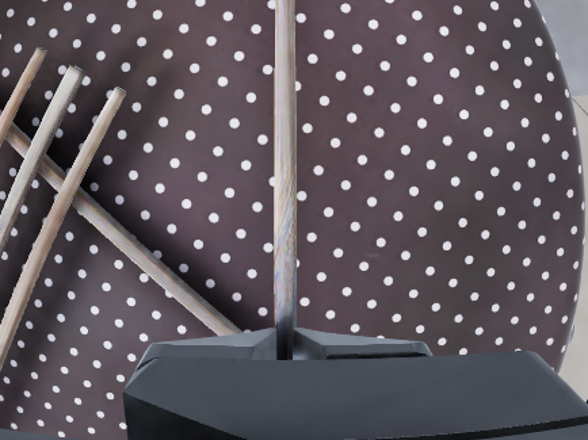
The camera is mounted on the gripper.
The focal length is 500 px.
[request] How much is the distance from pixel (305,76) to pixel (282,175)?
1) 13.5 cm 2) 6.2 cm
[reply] 2
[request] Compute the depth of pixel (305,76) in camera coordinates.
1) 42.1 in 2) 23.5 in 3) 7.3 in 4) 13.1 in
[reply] 3
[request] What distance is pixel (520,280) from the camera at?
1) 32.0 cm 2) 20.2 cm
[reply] 2
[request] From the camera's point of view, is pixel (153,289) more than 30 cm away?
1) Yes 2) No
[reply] 2
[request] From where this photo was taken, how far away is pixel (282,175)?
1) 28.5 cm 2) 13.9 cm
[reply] 2
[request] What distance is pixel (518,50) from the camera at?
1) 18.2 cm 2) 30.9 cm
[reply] 1
